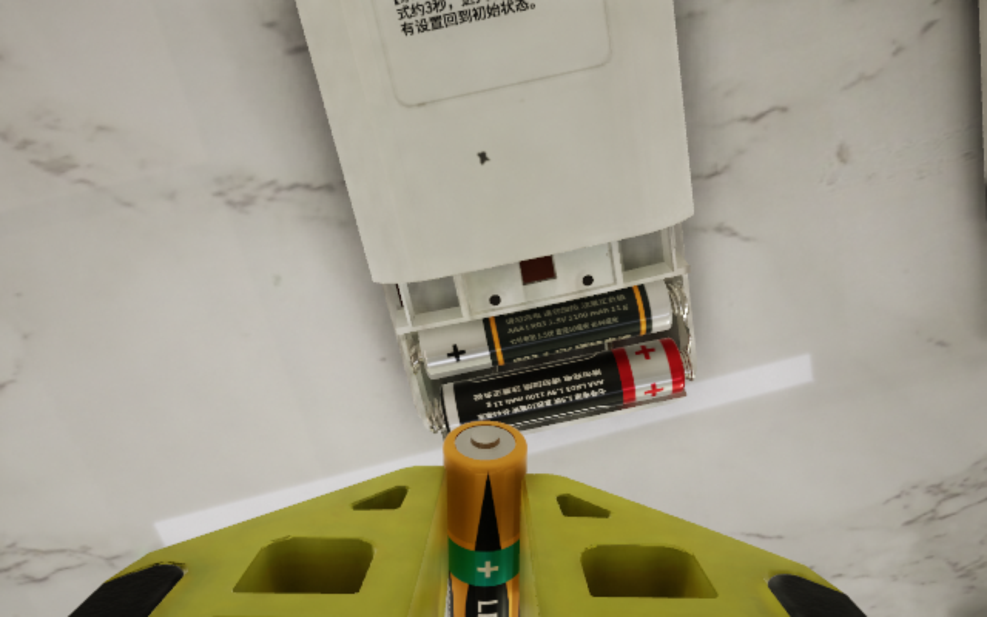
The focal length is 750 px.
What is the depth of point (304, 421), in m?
0.148
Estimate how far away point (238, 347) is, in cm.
14.1
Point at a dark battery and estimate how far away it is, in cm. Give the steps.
Pixel: (532, 400)
Endpoints: (442, 413), (683, 363)
Size in pixels = sqrt((683 - 442)**2 + (413 - 363)**2) = 246 px
True size ~ 4.3 cm
Distance = focal length * true size / size in pixels = 750 * 4.3 / 246 = 13.1 cm
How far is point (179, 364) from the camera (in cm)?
14.2
